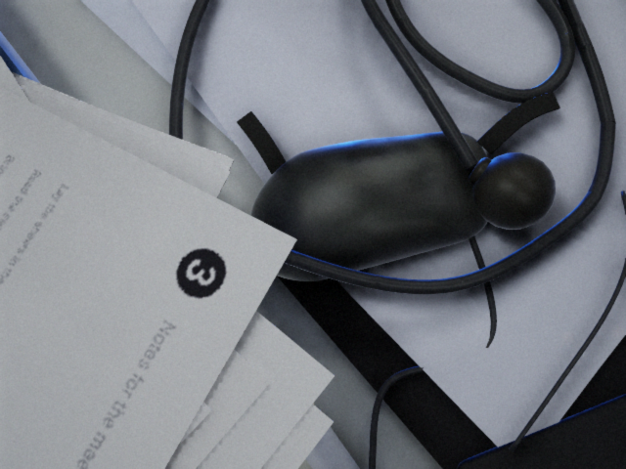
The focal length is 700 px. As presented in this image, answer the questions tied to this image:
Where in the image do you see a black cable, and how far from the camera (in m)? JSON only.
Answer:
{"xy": [416, 285], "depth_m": 0.306}

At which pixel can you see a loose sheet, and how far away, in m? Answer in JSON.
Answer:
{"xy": [288, 367], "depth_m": 0.216}

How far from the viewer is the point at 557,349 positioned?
31.2 centimetres

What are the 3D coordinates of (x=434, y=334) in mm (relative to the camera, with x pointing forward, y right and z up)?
(320, 56, -46)

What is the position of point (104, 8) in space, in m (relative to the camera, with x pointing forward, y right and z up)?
(0.380, -0.113, 0.123)

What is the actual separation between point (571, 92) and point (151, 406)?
9.63 inches

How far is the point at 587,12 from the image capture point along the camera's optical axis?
1.126 feet

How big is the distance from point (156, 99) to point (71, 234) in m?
0.152

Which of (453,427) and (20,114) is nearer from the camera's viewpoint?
(20,114)

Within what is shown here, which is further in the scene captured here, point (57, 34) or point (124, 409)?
point (57, 34)

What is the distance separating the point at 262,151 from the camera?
33.4 cm

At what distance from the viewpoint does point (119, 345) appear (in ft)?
0.721

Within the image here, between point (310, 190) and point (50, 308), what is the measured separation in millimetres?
125

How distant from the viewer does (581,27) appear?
1.097 feet

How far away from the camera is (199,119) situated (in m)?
0.362

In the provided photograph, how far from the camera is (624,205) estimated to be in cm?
30.9

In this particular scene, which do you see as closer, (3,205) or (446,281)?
(3,205)

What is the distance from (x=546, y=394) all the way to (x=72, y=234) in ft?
0.689

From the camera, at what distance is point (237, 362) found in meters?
0.217
